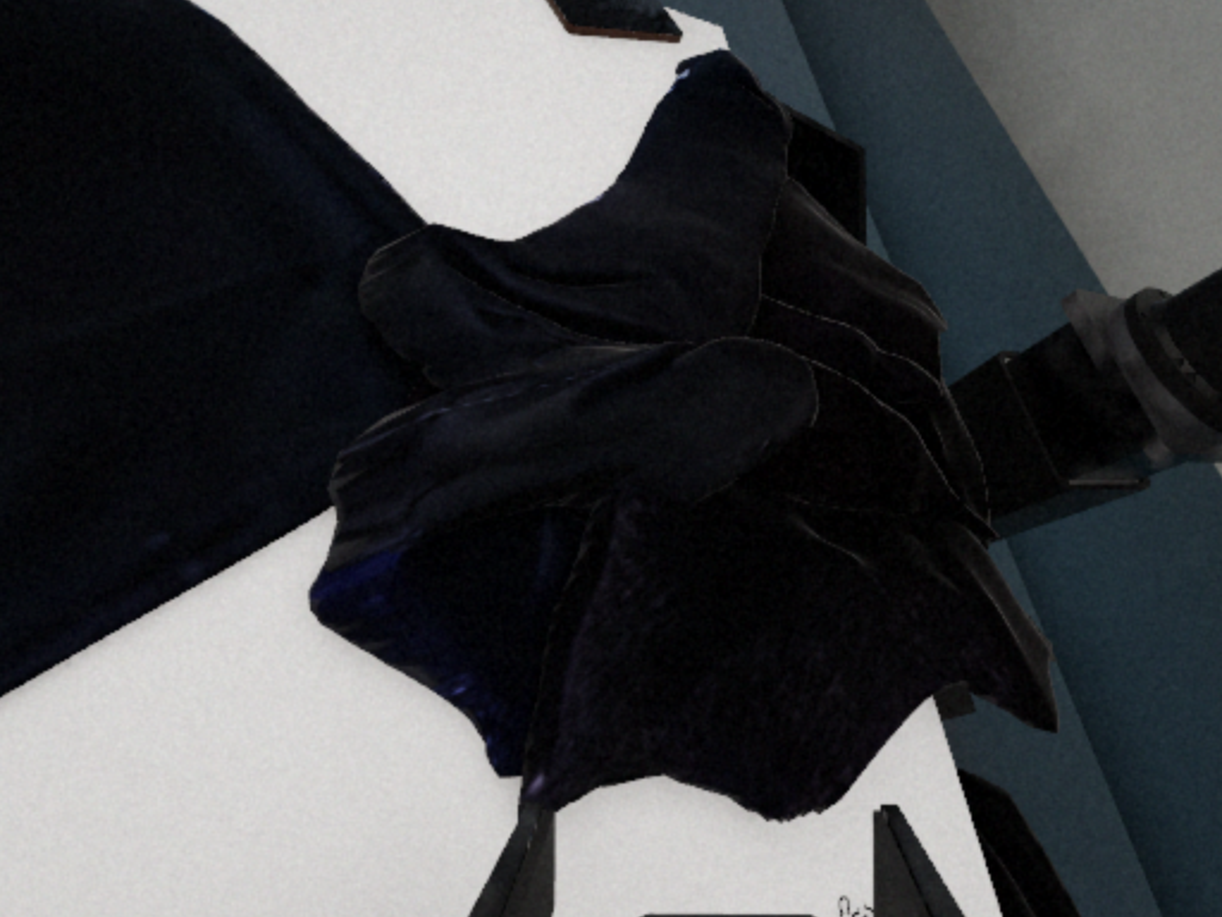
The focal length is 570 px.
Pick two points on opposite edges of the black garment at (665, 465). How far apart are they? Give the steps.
Real span ≈ 42.9 cm
Endpoints: (310, 586), (942, 371)
Span in pixels = √((942 - 310)² + (586 - 371)²) = 668 px
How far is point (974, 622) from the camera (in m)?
0.34
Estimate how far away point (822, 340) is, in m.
0.43
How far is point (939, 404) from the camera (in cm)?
49.4
